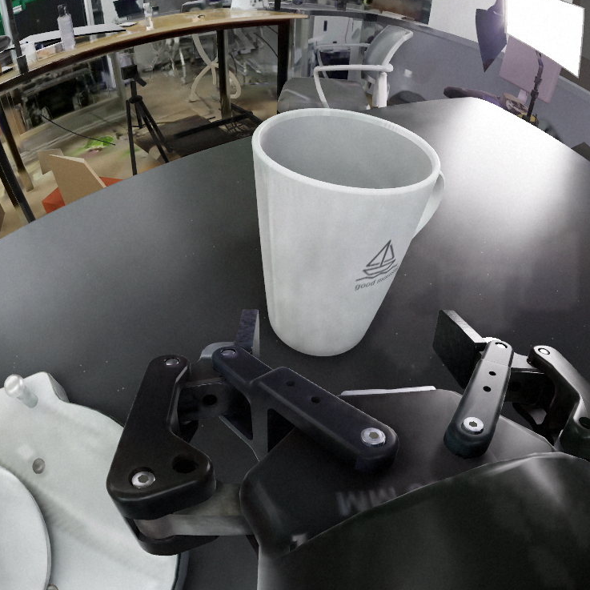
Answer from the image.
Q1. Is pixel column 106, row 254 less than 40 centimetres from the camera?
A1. Yes

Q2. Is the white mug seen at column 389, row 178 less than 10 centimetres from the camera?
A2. No

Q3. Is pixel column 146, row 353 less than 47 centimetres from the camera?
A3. Yes

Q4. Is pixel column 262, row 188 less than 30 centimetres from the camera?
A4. Yes

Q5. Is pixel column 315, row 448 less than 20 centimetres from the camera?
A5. Yes

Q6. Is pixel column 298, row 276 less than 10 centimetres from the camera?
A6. No

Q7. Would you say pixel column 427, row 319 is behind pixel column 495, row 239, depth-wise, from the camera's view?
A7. No

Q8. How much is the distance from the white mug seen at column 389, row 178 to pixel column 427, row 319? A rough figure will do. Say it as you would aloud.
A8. Eleven centimetres

